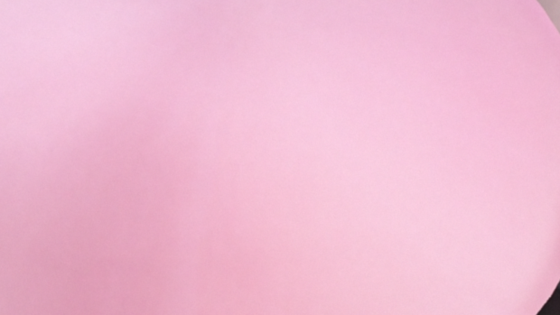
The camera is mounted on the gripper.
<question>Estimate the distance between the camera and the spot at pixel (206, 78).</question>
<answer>6.7 cm.</answer>
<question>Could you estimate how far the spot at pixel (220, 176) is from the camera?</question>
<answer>6.5 cm.</answer>
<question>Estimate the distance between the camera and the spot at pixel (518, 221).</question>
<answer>6.9 cm.</answer>
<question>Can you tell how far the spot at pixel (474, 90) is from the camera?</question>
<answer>7.5 cm.</answer>
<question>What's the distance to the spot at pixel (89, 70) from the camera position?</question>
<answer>7.2 cm.</answer>
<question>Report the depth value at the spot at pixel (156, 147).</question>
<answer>6.6 cm.</answer>
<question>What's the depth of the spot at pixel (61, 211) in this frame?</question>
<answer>6.6 cm.</answer>
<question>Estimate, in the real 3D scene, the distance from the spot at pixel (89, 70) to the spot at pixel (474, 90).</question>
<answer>3.9 cm.</answer>
